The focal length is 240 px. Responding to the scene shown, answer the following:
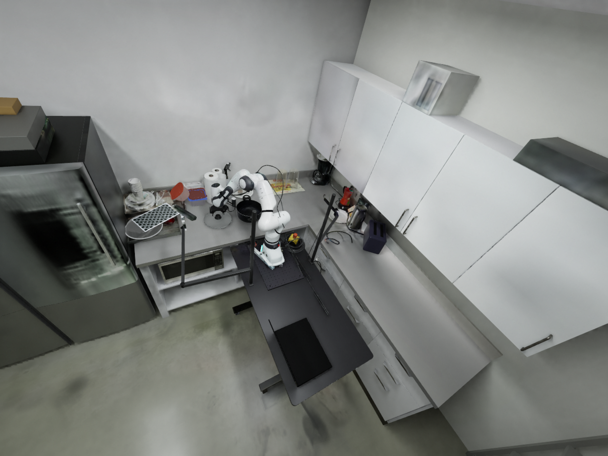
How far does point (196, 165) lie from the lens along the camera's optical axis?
7.501 feet

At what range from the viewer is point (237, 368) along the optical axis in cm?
220.5

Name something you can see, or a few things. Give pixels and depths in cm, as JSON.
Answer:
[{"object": "cupboard door", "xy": [339, 91], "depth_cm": 208.5}, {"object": "carton", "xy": [12, 128], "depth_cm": 116.1}, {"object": "fridge", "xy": [71, 214], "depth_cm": 135.8}, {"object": "laptop", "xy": [305, 351], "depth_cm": 149.3}]

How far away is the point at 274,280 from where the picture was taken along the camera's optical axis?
5.989 ft

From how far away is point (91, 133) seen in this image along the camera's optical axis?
62.76 inches

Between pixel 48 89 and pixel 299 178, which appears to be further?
pixel 299 178

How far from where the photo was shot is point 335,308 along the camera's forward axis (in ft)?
5.791

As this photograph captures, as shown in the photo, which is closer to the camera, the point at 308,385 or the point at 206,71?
the point at 308,385

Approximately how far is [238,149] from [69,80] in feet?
3.952

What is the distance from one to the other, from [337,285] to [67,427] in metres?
2.284

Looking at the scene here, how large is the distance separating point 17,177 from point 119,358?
1.696 metres

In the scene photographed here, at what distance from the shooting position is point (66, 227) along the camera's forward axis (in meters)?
1.388

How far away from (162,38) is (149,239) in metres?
1.414

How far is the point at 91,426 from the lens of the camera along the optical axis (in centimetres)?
176.8

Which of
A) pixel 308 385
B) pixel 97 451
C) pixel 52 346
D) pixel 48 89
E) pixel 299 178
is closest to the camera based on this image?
pixel 308 385

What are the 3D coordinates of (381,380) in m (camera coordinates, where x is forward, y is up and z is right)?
(1.962, -1.244, 0.631)

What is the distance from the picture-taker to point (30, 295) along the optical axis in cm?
157.8

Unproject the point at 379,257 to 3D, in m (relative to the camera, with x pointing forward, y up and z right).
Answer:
(2.278, -0.282, 0.714)
